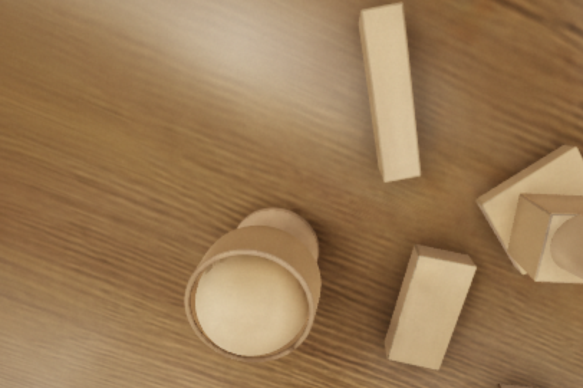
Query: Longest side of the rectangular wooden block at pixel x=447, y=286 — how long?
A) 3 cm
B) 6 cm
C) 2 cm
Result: B
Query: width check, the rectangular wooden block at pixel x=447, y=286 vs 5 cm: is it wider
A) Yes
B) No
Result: B
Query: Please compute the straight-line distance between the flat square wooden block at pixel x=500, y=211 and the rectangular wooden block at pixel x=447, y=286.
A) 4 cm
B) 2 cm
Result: A
